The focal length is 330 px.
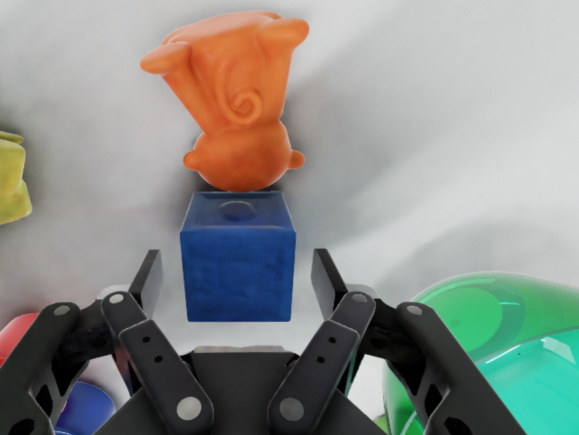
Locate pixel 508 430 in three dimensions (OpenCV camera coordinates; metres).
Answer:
(0.051, 0.052, 0.092)

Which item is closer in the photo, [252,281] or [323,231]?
[252,281]

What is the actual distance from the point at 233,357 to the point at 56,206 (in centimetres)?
15.8

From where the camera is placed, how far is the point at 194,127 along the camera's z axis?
0.582 feet

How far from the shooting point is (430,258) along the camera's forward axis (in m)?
0.237

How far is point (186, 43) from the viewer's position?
127 millimetres

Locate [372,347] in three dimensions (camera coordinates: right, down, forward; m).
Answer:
(0.029, 0.049, 0.133)

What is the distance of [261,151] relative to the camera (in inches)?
6.01

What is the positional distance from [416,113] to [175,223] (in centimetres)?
15.3

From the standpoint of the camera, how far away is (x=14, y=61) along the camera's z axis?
14.8cm

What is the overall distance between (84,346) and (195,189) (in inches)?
4.15

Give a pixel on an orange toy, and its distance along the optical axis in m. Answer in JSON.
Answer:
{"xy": [206, 74], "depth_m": 0.131}

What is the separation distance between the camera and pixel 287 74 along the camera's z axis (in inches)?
5.53

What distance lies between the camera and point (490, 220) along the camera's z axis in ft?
0.757

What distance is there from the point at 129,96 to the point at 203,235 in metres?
0.089

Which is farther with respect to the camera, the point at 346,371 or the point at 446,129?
the point at 446,129

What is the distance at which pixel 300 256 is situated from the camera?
0.731 feet

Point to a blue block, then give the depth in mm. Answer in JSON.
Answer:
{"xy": [227, 268], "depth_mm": 156}

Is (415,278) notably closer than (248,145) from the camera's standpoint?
No
